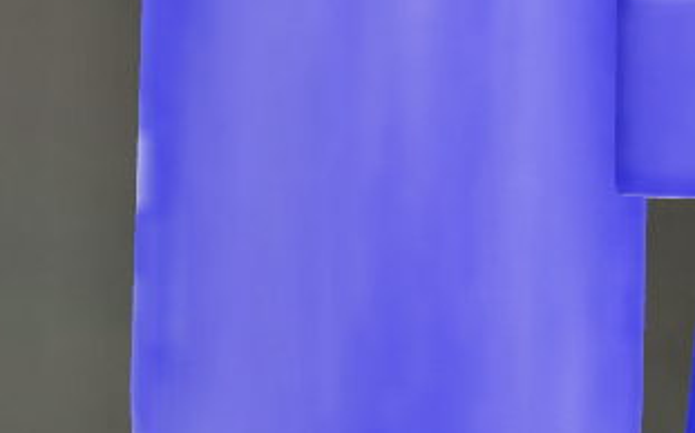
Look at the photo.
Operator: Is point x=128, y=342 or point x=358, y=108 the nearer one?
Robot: point x=358, y=108
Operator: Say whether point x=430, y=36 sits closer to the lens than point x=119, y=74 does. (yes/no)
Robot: yes
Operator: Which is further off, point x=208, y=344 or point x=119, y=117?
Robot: point x=119, y=117
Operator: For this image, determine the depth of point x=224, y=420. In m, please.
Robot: 0.063
